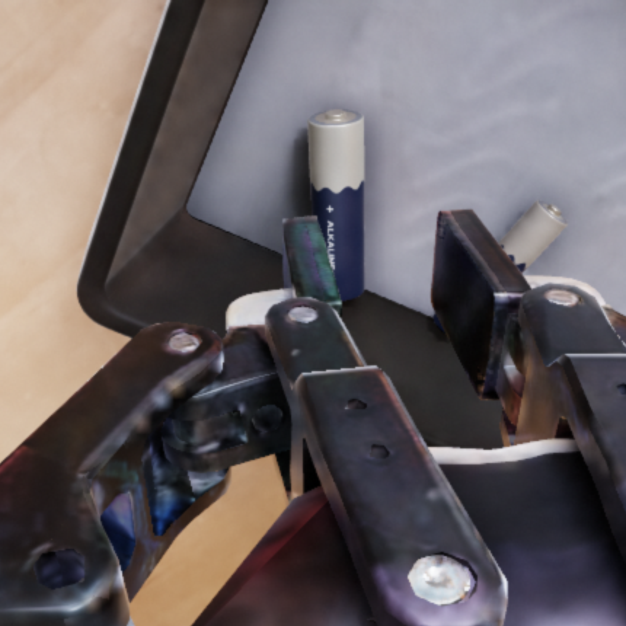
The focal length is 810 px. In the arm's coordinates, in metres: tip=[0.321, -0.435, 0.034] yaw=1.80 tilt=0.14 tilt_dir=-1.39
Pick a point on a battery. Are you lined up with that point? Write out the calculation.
Battery: at (535, 222)
Spot straight below the gripper: (367, 164)
Offset right in the picture ≈ 0.043 m
Offset up in the picture ≈ -0.013 m
Picture right, in the arm's axes = (cos(yaw), sin(yaw)) = (cos(1.80), sin(1.80)) = (-0.227, 0.974)
Picture up, in the arm's axes = (-sin(yaw), cos(yaw)) = (-0.974, -0.227)
Move = offset right * picture right + offset up * picture up = 0.043 * (-0.227, 0.974) + (-0.013) * (-0.974, -0.227) = (0.003, 0.045) m
Target = tip + move = (0.321, -0.435) + (0.003, 0.045) = (0.324, -0.390) m
Distance to move = sqrt(0.003^2 + 0.045^2) = 0.045 m
Lined up (within 0.02 m)? 0.045 >= 0.02, so no
